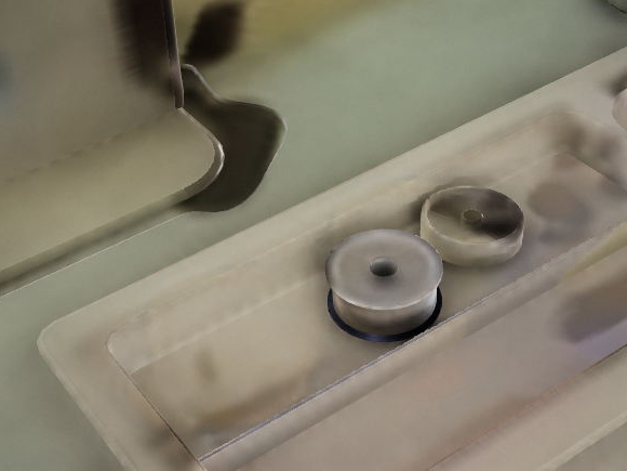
> the bobbin at [374, 300] broader than 0.04 metres
(yes/no)
No.
> How far off is the bobbin at [374, 300] from whoever took this picture in m? Leave out the unit.
0.248
